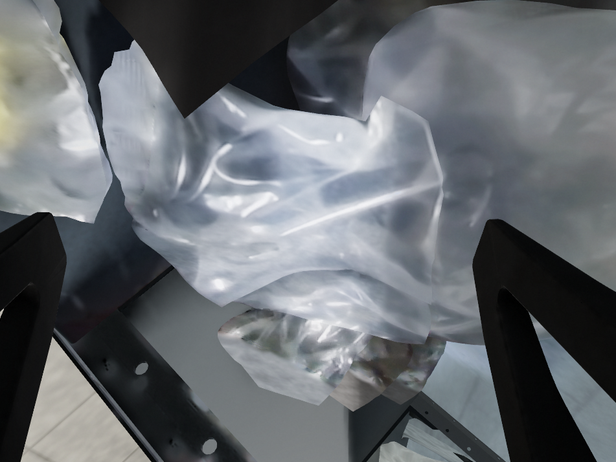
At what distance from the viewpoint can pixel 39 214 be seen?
10.9 cm

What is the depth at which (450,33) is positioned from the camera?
7.95 inches

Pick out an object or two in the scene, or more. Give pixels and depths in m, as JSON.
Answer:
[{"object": "crumpled clear bag", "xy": [252, 191], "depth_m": 0.233}]

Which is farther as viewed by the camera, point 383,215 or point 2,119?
point 383,215

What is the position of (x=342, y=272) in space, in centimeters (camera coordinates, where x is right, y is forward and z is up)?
(2.2, 35.5, -2.6)

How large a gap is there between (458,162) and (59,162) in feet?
0.586

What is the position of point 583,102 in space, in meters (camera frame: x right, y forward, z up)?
(0.101, 0.203, 0.047)

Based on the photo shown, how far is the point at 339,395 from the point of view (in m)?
0.666

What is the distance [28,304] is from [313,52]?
0.194 metres

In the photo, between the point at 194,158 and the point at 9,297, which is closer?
the point at 9,297

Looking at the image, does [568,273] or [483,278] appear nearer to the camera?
[568,273]

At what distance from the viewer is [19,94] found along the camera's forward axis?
0.170 m

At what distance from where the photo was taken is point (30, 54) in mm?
169

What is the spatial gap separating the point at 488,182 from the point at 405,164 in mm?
58

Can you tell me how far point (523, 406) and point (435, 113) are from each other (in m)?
0.166

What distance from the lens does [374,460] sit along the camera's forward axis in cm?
131.3

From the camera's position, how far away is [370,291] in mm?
354

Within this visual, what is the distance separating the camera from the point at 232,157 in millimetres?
217
